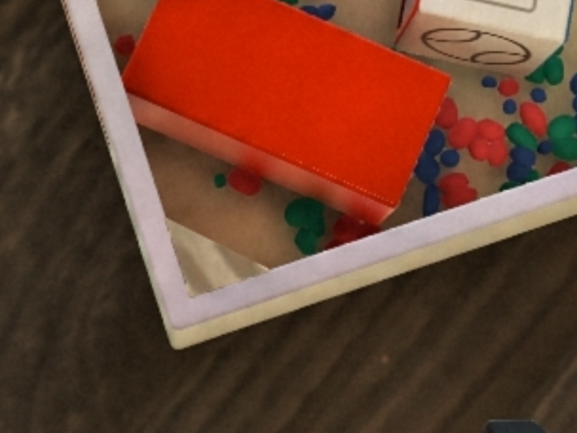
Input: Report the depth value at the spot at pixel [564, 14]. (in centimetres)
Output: approximately 27 cm
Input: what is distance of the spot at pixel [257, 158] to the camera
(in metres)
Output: approximately 0.27 m
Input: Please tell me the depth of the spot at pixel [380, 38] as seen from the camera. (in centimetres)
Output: approximately 30 cm
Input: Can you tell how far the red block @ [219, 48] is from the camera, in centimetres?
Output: approximately 26 cm
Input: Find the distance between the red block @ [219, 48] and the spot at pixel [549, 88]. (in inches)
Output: approximately 3 in
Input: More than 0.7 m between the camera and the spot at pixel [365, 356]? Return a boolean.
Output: false
